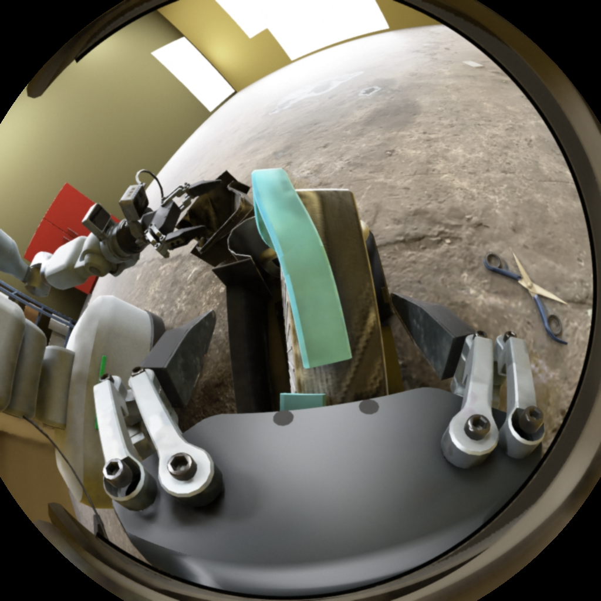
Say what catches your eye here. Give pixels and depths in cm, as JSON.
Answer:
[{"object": "brown rectangular block", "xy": [318, 337], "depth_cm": 9.4}, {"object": "blue handled scissors", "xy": [539, 290], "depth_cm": 22.7}]

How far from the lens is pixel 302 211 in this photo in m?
0.105

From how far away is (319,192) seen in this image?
12.7cm

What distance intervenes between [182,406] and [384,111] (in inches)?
36.13

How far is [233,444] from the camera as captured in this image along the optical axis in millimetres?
43

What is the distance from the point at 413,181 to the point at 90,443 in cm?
85.0

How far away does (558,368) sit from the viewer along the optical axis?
179mm

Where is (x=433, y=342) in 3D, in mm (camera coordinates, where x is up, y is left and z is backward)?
(-17, -54, -86)

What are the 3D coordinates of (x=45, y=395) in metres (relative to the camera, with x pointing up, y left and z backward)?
(-0.215, 0.574, -0.286)

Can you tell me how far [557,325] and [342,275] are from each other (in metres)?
0.358

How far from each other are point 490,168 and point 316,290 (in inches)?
21.19

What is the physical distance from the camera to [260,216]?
0.174 meters

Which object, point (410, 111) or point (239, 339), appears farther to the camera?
point (410, 111)

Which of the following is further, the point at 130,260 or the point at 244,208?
the point at 244,208

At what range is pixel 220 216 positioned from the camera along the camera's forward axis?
0.703m

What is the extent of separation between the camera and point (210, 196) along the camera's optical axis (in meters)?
0.654

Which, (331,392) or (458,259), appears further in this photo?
(458,259)

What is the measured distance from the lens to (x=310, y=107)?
0.930 metres
